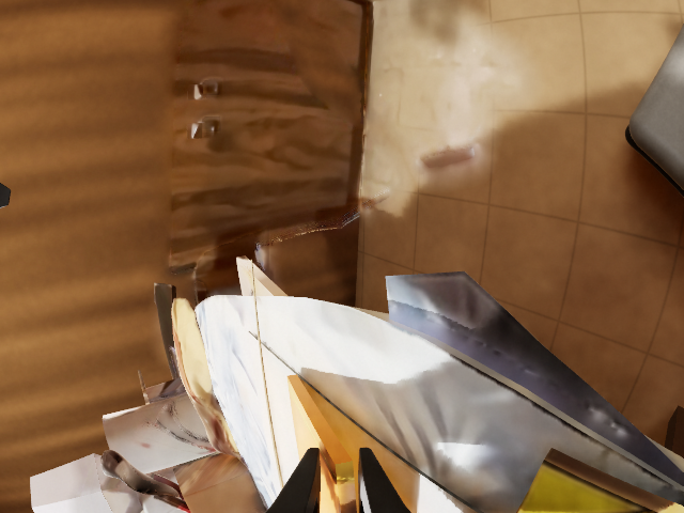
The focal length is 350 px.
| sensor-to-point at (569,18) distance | 0.55 m. |
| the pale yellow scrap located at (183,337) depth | 0.36 m. |
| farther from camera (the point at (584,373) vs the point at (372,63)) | The point at (372,63). |
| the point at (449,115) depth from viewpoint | 0.89 m. |
